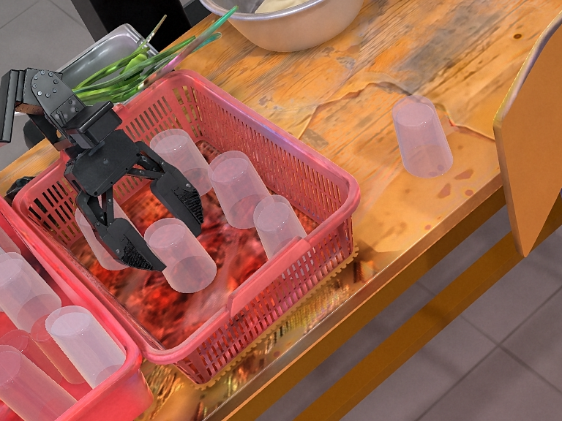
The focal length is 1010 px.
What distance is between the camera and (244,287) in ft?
3.500

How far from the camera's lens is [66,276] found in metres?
1.165

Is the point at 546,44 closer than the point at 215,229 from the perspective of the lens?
Yes

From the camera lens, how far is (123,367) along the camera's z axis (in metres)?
1.056

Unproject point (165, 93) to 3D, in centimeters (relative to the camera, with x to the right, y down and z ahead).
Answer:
(-15.7, -15.8, 136.3)

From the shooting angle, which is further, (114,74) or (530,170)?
(114,74)

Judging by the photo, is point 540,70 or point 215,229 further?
point 215,229

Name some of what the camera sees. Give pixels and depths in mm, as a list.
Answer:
- red plastic basket (235,291): 1067 mm
- translucent cup (186,251): 1193 mm
- green onions (172,61): 1336 mm

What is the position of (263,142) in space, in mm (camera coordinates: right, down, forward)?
(-23, -85, 1265)

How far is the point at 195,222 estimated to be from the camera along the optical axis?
121.9cm

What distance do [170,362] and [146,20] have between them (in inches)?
36.45

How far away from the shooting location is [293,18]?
1.392 m

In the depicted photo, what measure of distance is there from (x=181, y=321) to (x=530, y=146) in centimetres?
45.8

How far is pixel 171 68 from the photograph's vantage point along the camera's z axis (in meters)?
1.343

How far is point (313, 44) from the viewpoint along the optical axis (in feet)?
4.791

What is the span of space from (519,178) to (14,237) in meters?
0.708

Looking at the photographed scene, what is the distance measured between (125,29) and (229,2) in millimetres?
172

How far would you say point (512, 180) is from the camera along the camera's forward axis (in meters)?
1.064
